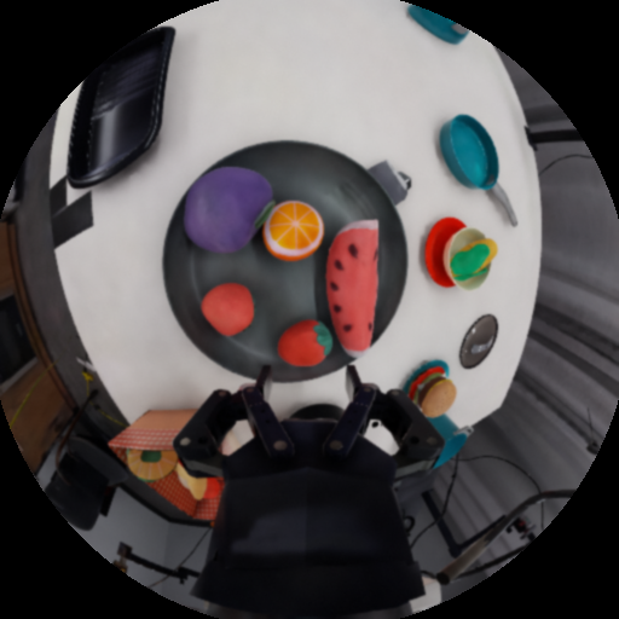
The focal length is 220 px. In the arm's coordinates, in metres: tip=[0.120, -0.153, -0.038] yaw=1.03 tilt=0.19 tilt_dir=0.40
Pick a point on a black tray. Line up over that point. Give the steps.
Black tray: at (129, 144)
Going straight down, the gripper lands at: (305, 358)
Offset right in the picture ≈ -0.203 m
Offset up in the picture ≈ 0.249 m
Picture right, in the arm's axes = (cos(yaw), sin(yaw)) = (cos(1.03), sin(1.03)) = (0.515, 0.857)
Picture up, in the arm's axes = (-sin(yaw), cos(yaw)) = (-0.857, 0.515)
Move = offset right × picture right + offset up × picture up = -0.203 × (0.515, 0.857) + 0.249 × (-0.857, 0.515) = (-0.318, -0.046) m
Target = tip + move = (0.120, -0.153) + (-0.318, -0.046) = (-0.198, -0.199) m
Length of the move = √((-0.318)² + (-0.046)²) = 0.321 m
Lined up to begin with (within 0.02 m)? 0.321 ≥ 0.02, so no
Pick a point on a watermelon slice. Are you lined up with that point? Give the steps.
Watermelon slice: at (351, 255)
Going straight down, the gripper lands at: (305, 358)
Offset right in the picture ≈ 0.041 m
Offset up in the picture ≈ 0.097 m
Picture right, in the arm's axes = (cos(yaw), sin(yaw)) = (cos(1.03), sin(1.03)) = (0.515, 0.857)
Picture up, in the arm's axes = (-sin(yaw), cos(yaw)) = (-0.857, 0.515)
Move = offset right × picture right + offset up × picture up = 0.041 × (0.515, 0.857) + 0.097 × (-0.857, 0.515) = (-0.062, 0.085) m
Target = tip + move = (0.120, -0.153) + (-0.062, 0.085) = (0.058, -0.068) m
Length of the move = √((-0.062)² + 0.085²) = 0.105 m
Lined up (within 0.02 m)? 0.105 ≥ 0.02, so no
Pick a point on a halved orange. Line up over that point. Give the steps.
Halved orange: at (284, 225)
Going straight down, the gripper lands at: (305, 358)
Offset right in the picture ≈ -0.017 m
Offset up in the picture ≈ 0.123 m
Picture right, in the arm's axes = (cos(yaw), sin(yaw)) = (cos(1.03), sin(1.03)) = (0.515, 0.857)
Picture up, in the arm's axes = (-sin(yaw), cos(yaw)) = (-0.857, 0.515)
Move = offset right × picture right + offset up × picture up = -0.017 × (0.515, 0.857) + 0.123 × (-0.857, 0.515) = (-0.114, 0.049) m
Target = tip + move = (0.120, -0.153) + (-0.114, 0.049) = (0.006, -0.104) m
Length of the move = √((-0.114)² + 0.049²) = 0.124 m
Lined up to begin with (within 0.02 m)? 0.124 ≥ 0.02, so no
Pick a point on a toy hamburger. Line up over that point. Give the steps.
Toy hamburger: at (429, 394)
Going straight down, the gripper lands at: (305, 358)
Offset right in the picture ≈ 0.180 m
Offset up in the picture ≈ -0.092 m
Picture right, in the arm's axes = (cos(yaw), sin(yaw)) = (cos(1.03), sin(1.03)) = (0.515, 0.857)
Picture up, in the arm's axes = (-sin(yaw), cos(yaw)) = (-0.857, 0.515)
Move = offset right × picture right + offset up × picture up = 0.180 × (0.515, 0.857) + (-0.092) × (-0.857, 0.515) = (0.172, 0.107) m
Target = tip + move = (0.120, -0.153) + (0.172, 0.107) = (0.292, -0.046) m
Length of the move = √(0.172² + 0.107²) = 0.203 m
Lined up to begin with (within 0.02 m)? 0.203 ≥ 0.02, so no
